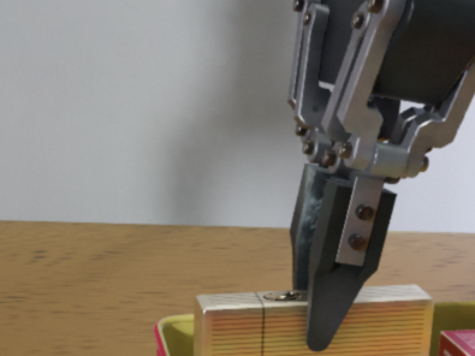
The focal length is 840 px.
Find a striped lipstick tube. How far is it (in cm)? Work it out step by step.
Pixel: (232, 348)
Edges: (193, 339), (431, 327)
Size in the image = √((431 - 193)² + (339 - 327)²) = 238 px
Real size ≈ 8.5 cm
Distance from the camera = focal length · real size / size in the image = 840 · 8.5 / 238 = 30.0 cm
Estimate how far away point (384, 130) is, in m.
0.296
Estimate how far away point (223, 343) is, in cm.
28.8
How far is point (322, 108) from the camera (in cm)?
29.1
